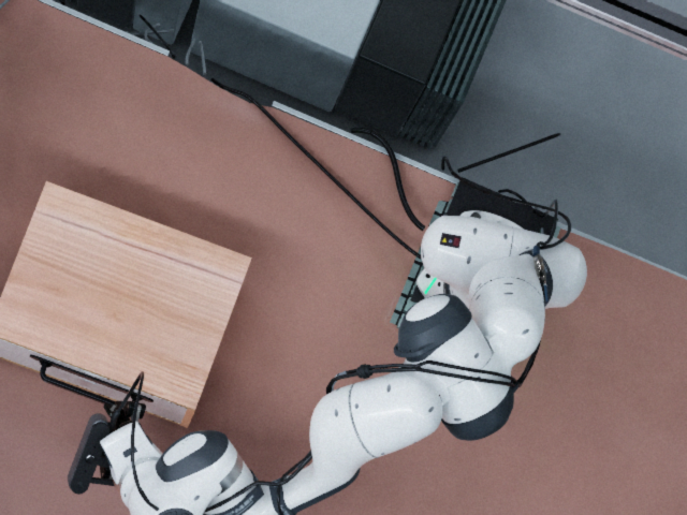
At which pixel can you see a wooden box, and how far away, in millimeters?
[76,271], 4237 millimeters

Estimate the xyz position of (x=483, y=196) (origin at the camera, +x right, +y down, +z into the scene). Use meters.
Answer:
(0.233, -0.101, 4.531)

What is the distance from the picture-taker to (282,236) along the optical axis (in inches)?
177.12

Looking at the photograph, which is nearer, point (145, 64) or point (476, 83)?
point (145, 64)

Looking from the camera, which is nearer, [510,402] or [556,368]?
[510,402]

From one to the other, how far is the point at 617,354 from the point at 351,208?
50.4cm

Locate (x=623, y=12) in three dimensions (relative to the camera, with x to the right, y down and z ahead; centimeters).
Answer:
(35.0, -30.7, 340.5)

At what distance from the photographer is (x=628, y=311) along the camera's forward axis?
454.2 centimetres

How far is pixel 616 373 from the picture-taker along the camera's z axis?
4.518m

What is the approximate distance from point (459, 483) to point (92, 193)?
76.7 centimetres

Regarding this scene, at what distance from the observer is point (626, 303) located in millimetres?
4544

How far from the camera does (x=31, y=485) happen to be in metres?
4.371

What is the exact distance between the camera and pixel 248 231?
449.4 cm

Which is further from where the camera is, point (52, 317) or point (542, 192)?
point (542, 192)

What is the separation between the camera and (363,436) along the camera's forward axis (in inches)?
150.23

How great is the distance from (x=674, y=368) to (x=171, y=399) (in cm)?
87.8

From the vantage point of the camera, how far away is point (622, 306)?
14.902 feet

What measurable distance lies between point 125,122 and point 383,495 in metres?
0.748
